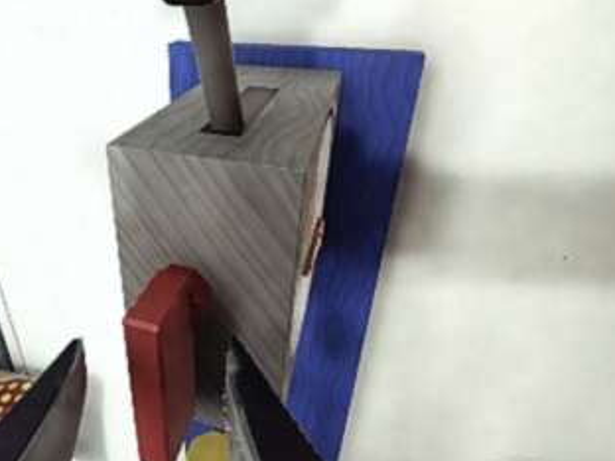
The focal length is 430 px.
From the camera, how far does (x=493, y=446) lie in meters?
0.31

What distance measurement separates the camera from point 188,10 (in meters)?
0.08

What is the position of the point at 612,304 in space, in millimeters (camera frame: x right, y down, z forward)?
(131, 30, 246)

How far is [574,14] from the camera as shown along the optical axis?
0.598 feet

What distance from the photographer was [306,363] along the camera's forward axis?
27.8 centimetres

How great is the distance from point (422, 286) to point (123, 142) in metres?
0.19

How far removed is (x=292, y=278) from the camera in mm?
109

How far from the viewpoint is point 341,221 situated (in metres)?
0.22

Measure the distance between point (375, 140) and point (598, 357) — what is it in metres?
0.16

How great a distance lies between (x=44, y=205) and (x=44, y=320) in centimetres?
11.7

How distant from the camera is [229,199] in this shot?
0.328 feet

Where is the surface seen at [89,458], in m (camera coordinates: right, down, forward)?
(-0.227, 0.229, 0.420)

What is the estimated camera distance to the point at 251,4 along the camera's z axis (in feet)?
0.61

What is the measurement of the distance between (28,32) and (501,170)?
25.3 cm

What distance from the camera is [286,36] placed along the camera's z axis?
19.3 centimetres

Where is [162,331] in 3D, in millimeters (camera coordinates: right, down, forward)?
(-33, 22, 92)
